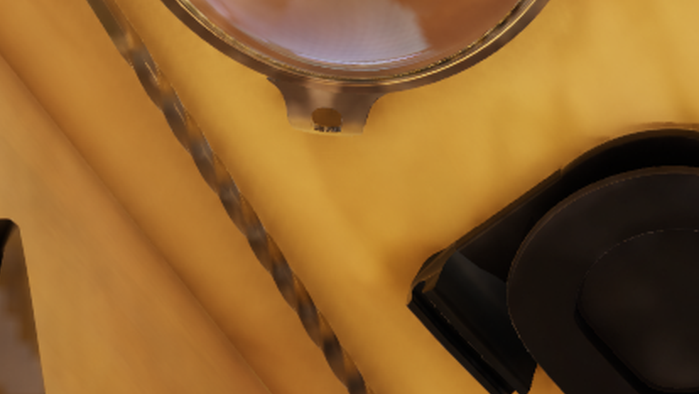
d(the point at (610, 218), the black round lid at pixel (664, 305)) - 0.9 in.
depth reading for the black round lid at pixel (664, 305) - 14.1 in.
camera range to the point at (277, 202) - 14.4 in.
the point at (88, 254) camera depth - 13.9 in.
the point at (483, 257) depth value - 14.4 in.
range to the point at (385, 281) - 14.8 in.
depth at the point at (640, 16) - 13.4 in.
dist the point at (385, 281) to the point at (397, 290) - 0.1 in.
